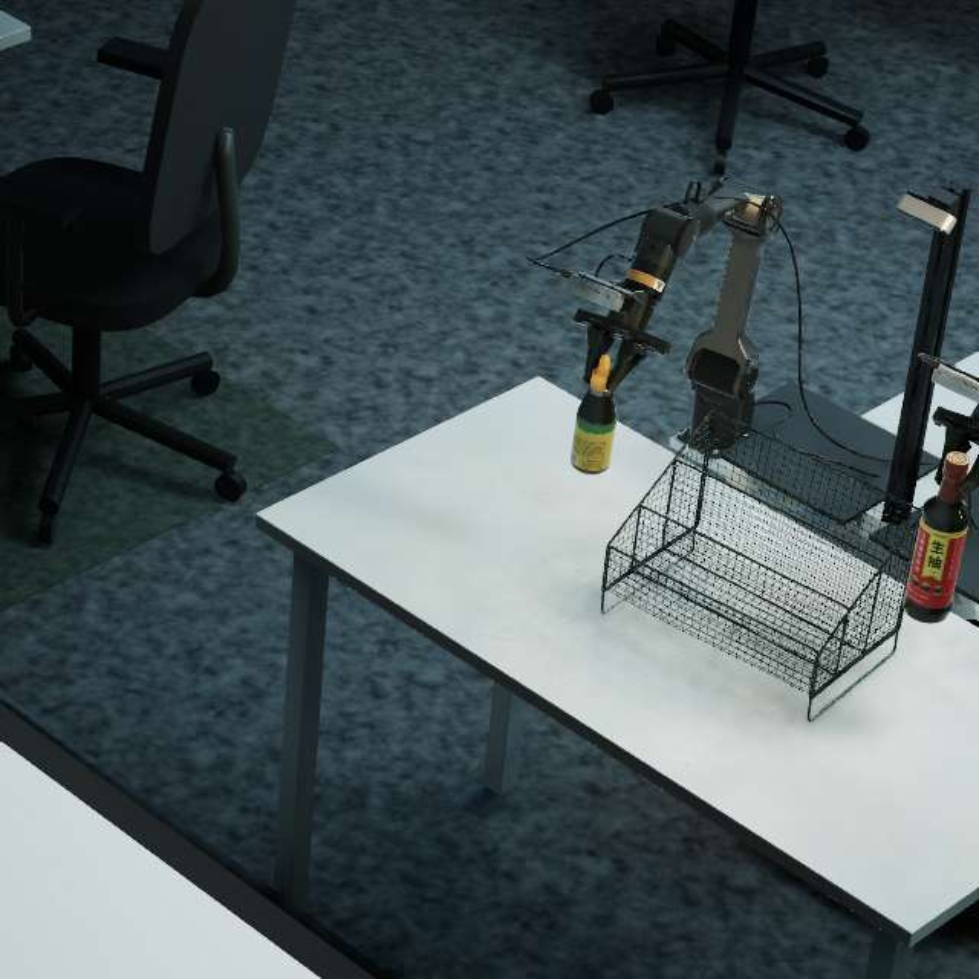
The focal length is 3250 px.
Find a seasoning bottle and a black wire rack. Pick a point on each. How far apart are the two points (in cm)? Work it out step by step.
Seasoning bottle: pixel (932, 577), depth ≈ 422.8 cm
Black wire rack: pixel (679, 559), depth ≈ 449.8 cm
Difference in the image plane ≈ 31.3 cm
Depth difference = 449.8 − 422.8 = 27.0 cm
Straight-line distance = √(difference in the image plane² + depth difference²) = √(31.3² + 27.0²) = 41.3 cm
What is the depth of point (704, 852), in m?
5.308
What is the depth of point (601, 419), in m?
4.468
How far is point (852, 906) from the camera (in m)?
4.096
